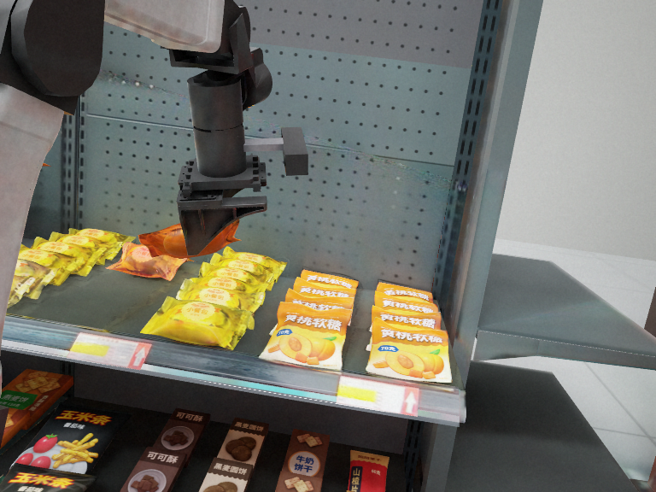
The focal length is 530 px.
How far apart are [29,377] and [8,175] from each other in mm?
891

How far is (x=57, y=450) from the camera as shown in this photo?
0.85 m

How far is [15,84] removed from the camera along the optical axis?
0.995 feet

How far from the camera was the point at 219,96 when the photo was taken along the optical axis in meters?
0.56

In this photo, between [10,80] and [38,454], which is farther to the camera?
[38,454]

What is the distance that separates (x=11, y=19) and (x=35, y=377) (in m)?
0.95

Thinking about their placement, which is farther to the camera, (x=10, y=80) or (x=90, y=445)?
(x=90, y=445)

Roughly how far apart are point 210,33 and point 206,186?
0.17 m

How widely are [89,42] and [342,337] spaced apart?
464mm

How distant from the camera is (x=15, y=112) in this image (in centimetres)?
30.7

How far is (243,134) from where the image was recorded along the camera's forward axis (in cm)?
60.4

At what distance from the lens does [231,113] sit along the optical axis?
57.6cm

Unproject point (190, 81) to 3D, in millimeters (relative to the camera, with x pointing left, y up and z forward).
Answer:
(147, 176, 571)

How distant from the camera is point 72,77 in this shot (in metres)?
0.33

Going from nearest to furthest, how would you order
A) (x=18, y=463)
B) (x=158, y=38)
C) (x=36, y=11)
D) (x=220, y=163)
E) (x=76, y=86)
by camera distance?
(x=36, y=11) → (x=76, y=86) → (x=158, y=38) → (x=220, y=163) → (x=18, y=463)

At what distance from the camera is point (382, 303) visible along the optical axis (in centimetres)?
84.8

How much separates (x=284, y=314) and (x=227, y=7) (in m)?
0.40

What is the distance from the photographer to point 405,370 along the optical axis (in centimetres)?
64.7

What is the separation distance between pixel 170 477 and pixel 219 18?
69.5 centimetres

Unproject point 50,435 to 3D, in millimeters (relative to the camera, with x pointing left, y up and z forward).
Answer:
(452, -309, 870)

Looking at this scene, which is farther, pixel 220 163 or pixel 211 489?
pixel 211 489

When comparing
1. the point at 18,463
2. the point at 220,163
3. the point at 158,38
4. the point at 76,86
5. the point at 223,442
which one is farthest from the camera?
the point at 223,442

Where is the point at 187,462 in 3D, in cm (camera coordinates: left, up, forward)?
(24.1, -37.1, 91.5)
